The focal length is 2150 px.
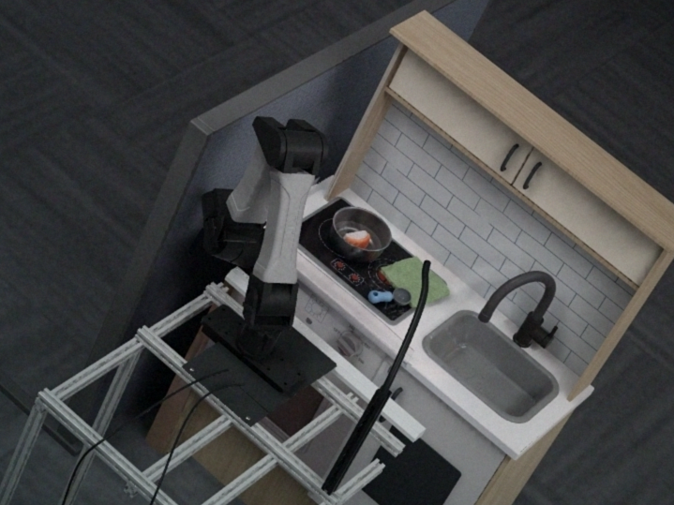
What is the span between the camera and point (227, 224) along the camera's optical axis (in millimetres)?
3785

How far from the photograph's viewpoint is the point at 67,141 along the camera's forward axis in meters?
5.00

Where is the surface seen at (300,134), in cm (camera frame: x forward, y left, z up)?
(361.0, 6.2, 19.9)

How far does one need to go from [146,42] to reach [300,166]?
6.049ft

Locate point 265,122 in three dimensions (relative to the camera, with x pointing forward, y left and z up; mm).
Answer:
(3637, 121, 221)

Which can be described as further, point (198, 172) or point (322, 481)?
point (198, 172)

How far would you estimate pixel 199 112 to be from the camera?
17.227 ft

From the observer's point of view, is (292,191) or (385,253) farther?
(385,253)

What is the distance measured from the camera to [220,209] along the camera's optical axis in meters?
3.85

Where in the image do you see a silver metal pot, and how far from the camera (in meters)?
(346, 217), 4.088 meters

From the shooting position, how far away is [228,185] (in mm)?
4033

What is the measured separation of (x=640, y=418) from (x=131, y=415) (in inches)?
50.56

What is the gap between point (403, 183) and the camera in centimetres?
411.7

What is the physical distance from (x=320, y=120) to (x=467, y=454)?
745 millimetres

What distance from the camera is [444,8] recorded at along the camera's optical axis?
437.2 centimetres

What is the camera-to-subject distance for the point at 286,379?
3.71 metres

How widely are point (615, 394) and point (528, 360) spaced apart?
109.2 centimetres

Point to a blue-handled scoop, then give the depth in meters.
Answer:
(398,295), 4.007 meters

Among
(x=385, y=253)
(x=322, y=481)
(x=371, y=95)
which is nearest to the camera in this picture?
(x=322, y=481)
